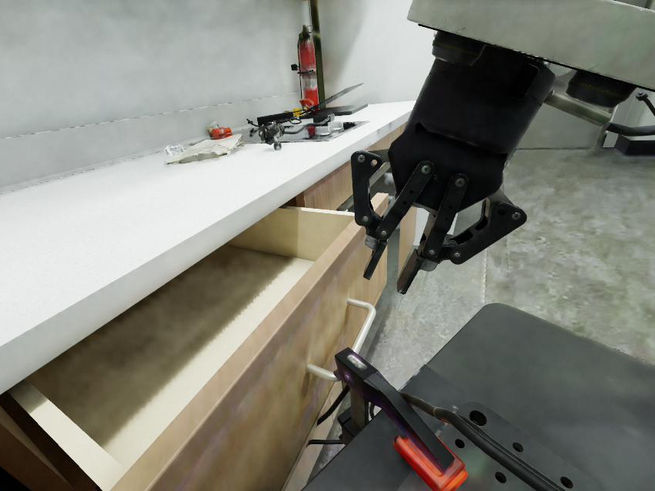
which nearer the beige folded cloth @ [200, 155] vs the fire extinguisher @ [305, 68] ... The beige folded cloth.
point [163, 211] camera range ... 36 cm.
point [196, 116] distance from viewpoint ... 95 cm.
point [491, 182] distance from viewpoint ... 21 cm.
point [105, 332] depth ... 40 cm.
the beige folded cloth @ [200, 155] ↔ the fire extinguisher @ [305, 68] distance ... 94 cm.
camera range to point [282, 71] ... 137 cm.
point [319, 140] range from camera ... 70 cm.
